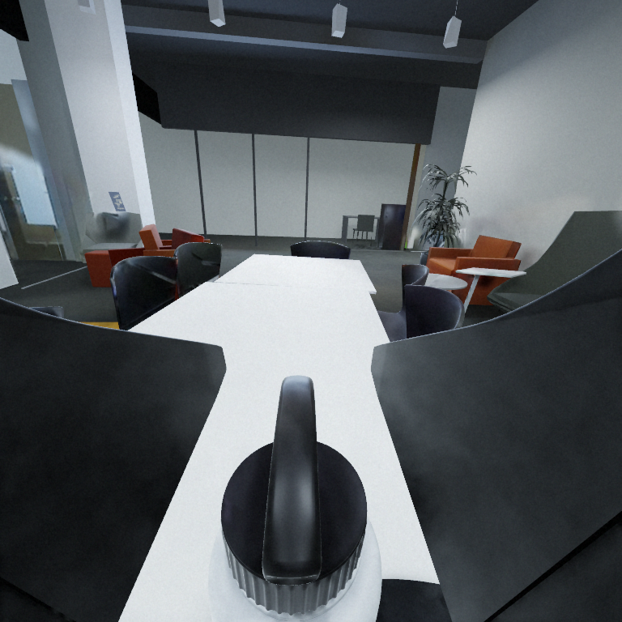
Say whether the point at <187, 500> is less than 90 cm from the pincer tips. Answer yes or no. Yes
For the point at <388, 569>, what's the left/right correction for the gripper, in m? 0.089 m to the right, approximately.
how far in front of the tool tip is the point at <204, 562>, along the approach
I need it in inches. About 1.3 in along the axis.
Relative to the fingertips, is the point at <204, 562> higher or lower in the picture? In the picture, the point at <204, 562> appears lower than the fingertips.
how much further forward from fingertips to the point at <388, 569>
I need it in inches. Something like 1.1 in.
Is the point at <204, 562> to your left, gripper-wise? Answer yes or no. Yes
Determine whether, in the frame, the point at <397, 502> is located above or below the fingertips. The point at <397, 502> appears below the fingertips in the frame.
